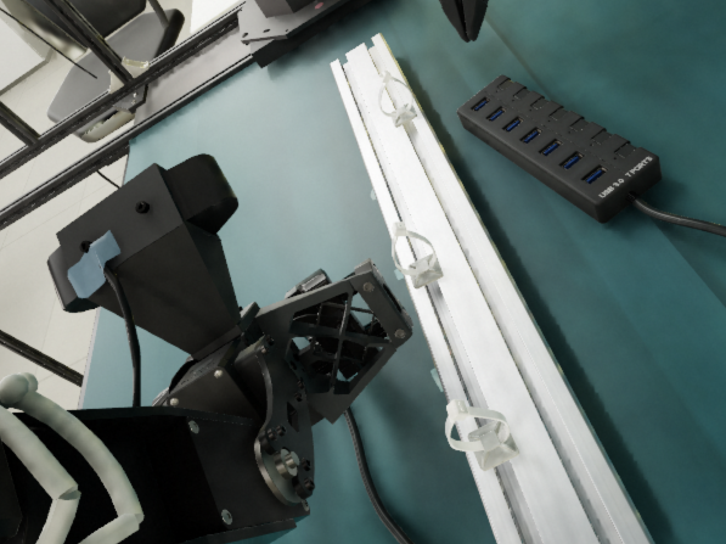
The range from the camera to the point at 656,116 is 15.2 inches.
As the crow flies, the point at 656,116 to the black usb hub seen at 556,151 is 2.9 inches.
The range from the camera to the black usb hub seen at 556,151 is 15.1 inches.
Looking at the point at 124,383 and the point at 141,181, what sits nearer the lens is the point at 141,181.
